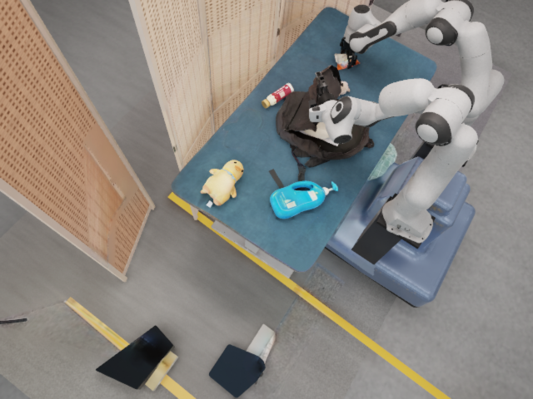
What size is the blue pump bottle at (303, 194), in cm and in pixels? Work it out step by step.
Real size: about 23.8 cm
Endpoints: (272, 207), (322, 188)
Apparent size = sqrt((322 - 272)^2 + (207 - 188)^2) = 53 px
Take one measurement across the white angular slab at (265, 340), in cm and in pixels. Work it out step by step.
Real size: about 15.5 cm
Endpoints: (256, 355), (272, 330)
Apparent size = sqrt((272 - 256)^2 + (355 - 330)^2) = 30 px
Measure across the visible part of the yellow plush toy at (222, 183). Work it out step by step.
Real size: about 20.8 cm
Endpoints: (214, 203), (234, 159)
Apparent size = sqrt((234 - 214)^2 + (203 - 159)^2) = 48 px
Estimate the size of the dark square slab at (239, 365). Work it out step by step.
Real size: about 21.8 cm
Endpoints: (224, 388), (249, 352)
Apparent size = sqrt((249 - 224)^2 + (388 - 352)^2) = 44 px
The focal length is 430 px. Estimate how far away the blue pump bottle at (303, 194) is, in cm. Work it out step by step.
Depth = focal length * real size / apparent size = 430 * 23.8 / 53 = 193.1 cm
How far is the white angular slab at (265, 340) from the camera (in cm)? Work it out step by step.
Depth = focal length * real size / apparent size = 430 * 15.5 / 30 = 222.2 cm
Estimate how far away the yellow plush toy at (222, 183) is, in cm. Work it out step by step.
Depth = focal length * real size / apparent size = 430 * 20.8 / 48 = 186.3 cm
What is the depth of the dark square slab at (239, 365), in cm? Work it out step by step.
Depth = focal length * real size / apparent size = 430 * 21.8 / 44 = 213.0 cm
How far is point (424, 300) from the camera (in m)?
2.210
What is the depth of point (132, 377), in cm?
213.0
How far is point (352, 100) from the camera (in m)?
1.565
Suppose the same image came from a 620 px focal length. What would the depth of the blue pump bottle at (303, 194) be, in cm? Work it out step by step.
Depth = focal length * real size / apparent size = 620 * 23.8 / 53 = 278.4 cm
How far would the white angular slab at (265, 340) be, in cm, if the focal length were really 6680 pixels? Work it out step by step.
Depth = focal length * real size / apparent size = 6680 * 15.5 / 30 = 3451.3 cm
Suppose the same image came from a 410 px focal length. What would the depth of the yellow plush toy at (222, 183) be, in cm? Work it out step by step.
Depth = focal length * real size / apparent size = 410 * 20.8 / 48 = 177.7 cm
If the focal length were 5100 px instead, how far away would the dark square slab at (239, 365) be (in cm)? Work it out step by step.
Depth = focal length * real size / apparent size = 5100 * 21.8 / 44 = 2526.8 cm
